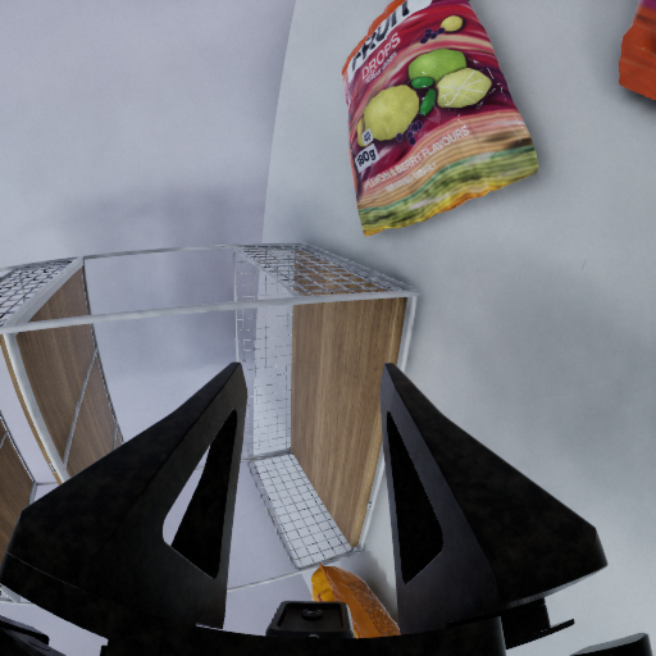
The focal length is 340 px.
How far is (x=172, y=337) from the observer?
580 mm

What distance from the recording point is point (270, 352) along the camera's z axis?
543 mm

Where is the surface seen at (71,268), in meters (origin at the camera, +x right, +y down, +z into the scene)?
(-0.220, -0.051, 0.230)

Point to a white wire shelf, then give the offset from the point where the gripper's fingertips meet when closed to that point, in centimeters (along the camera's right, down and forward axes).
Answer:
[27, 310], offset (-16.8, -2.5, 3.6)

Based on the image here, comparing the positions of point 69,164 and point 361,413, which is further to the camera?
point 69,164

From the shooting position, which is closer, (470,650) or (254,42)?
(470,650)

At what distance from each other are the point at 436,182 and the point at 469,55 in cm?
7.4

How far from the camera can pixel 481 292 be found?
168 mm

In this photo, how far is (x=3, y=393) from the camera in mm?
455

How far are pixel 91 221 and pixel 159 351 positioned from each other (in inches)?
10.79

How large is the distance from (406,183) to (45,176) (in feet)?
1.62

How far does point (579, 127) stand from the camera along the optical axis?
9.8cm

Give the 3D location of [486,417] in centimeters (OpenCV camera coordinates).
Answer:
(8.9, 5.0, 17.1)

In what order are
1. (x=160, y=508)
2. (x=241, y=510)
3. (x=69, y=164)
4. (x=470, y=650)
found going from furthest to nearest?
(x=241, y=510), (x=69, y=164), (x=160, y=508), (x=470, y=650)

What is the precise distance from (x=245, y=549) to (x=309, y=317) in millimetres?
628

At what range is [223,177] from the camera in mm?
463

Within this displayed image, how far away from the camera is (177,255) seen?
0.50m

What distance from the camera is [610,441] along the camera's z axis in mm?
104
